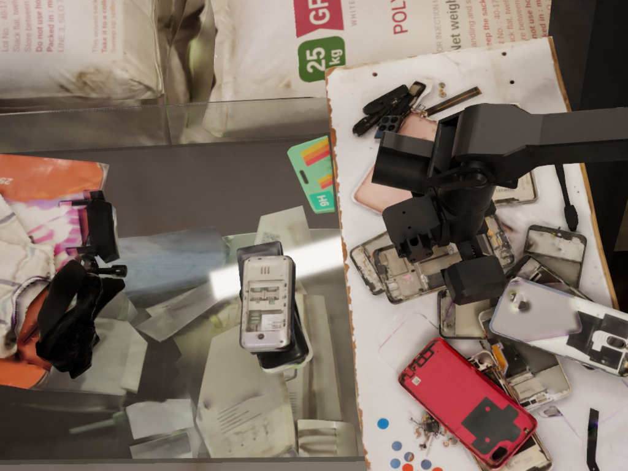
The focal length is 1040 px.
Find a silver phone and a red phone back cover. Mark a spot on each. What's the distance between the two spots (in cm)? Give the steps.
Silver phone: at (268, 298), depth: about 128.7 cm
Red phone back cover: at (457, 397), depth: about 122.8 cm
Difference in the image plane: about 25.2 cm
Depth difference = 128.7 - 122.8 = 5.9 cm
Total distance = sqrt(difference in the image plane^2 + depth difference^2) = sqrt(25.2^2 + 5.9^2) = 25.9 cm
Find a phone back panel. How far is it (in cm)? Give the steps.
Position in the image: (536, 316)
Edge pixels: (556, 355), (577, 296)
Size in the image = sqrt((577 - 556)^2 + (355 - 296)^2) = 63 px
Real size: about 7.8 cm
Distance = focal length * real size / size in the image = 1040 * 7.8 / 63 = 128.8 cm
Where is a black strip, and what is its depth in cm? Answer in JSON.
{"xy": [593, 421], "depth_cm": 120.3}
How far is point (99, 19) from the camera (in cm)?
203.2
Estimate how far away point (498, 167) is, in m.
1.014
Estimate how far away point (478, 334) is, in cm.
126.9
